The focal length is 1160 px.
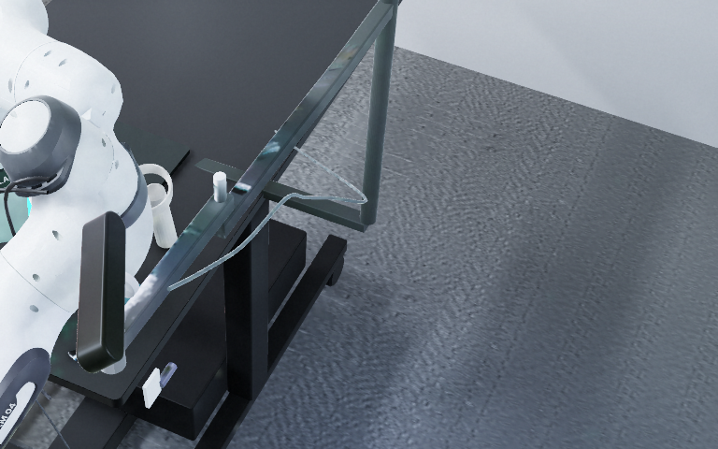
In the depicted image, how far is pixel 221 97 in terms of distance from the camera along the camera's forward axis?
212.6 cm

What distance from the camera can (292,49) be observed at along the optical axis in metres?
2.236

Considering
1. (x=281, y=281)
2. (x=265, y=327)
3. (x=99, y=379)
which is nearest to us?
(x=99, y=379)

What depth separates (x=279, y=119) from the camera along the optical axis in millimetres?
2096

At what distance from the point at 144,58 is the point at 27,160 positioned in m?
0.921

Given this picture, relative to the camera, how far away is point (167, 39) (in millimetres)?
2231

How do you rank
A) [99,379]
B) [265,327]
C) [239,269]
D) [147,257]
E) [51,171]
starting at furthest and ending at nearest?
[265,327] > [239,269] > [147,257] > [99,379] > [51,171]

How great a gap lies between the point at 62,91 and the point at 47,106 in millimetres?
89

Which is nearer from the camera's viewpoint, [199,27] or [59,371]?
[59,371]

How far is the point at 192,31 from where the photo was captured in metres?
2.253

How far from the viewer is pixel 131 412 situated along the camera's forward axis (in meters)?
2.410

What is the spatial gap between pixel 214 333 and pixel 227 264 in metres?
0.312

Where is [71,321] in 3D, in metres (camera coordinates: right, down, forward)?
(-0.436, 0.147, 1.756)

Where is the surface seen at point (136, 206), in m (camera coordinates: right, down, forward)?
(-0.275, -0.023, 1.435)

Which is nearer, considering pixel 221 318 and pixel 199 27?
pixel 199 27

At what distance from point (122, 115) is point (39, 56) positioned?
0.643m

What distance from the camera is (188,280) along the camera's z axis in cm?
114.7

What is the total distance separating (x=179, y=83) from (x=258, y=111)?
16.5cm

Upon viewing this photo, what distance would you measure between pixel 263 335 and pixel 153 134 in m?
0.537

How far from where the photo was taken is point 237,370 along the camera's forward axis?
2.399 metres

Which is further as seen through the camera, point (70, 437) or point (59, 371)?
point (70, 437)

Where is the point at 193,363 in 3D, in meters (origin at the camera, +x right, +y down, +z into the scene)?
(-0.340, 0.285, 2.374)

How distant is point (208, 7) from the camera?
2.308 m
